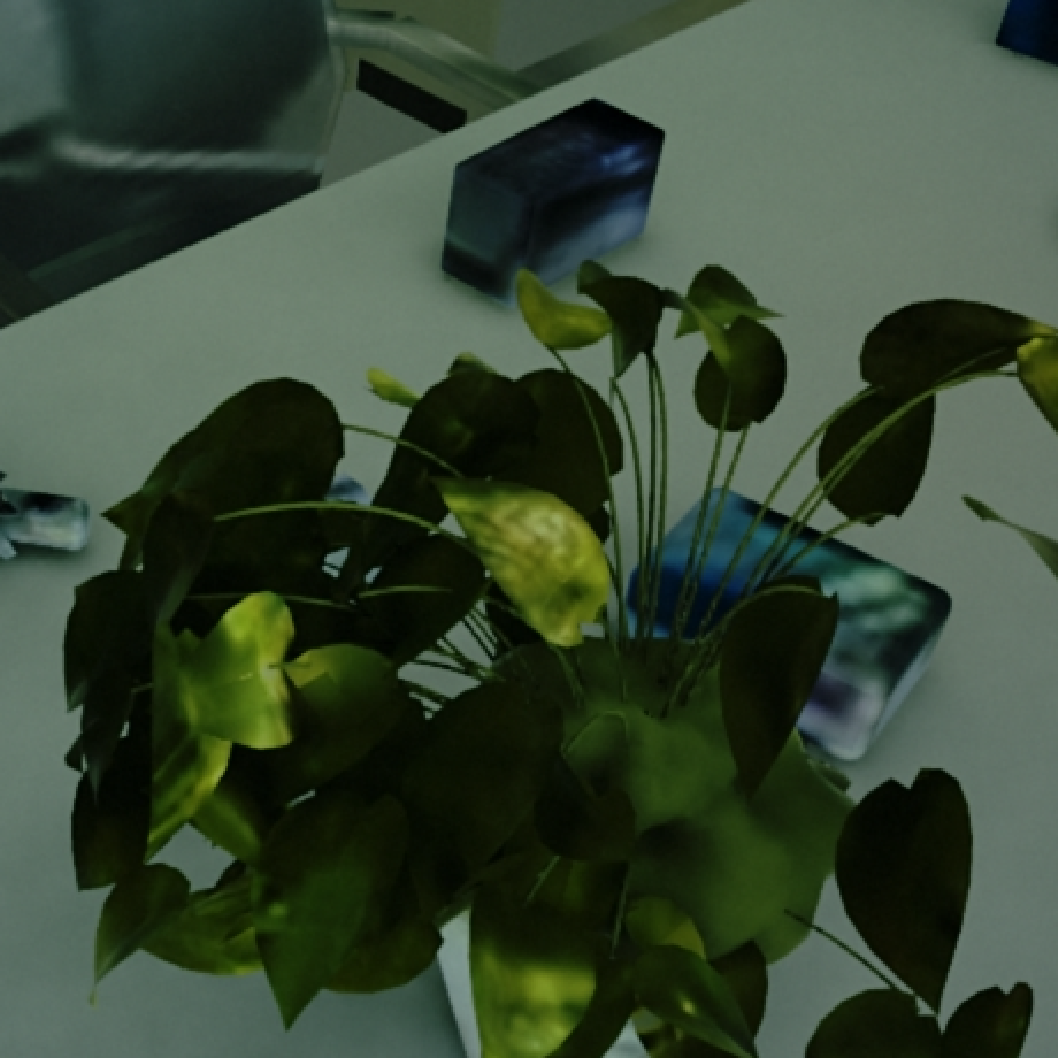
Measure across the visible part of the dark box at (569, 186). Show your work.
Physical span ≈ 17.3 cm
Edges: (441, 260), (664, 132)
Span in the image = √((664 − 441)² + (260 − 132)²) = 257 px
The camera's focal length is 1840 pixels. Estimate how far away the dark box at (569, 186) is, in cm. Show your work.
Depth = focal length × physical span / span in the image = 1840 × 17.3 / 257 = 123.9 cm
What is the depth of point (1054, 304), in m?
1.265
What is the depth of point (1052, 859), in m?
0.892
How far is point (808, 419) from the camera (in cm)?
114.5
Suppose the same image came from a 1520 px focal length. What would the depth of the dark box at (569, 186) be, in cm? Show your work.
Depth = focal length × physical span / span in the image = 1520 × 17.3 / 257 = 102.3 cm
